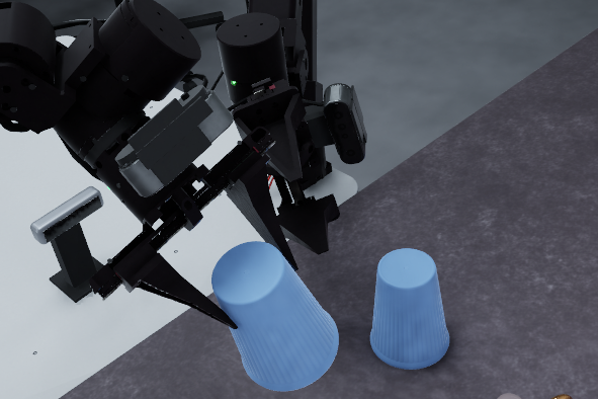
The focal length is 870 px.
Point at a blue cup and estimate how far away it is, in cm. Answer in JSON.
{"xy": [408, 290], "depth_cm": 80.7}
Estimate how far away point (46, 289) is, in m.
1.057
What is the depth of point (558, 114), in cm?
112.6
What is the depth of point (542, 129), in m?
1.110
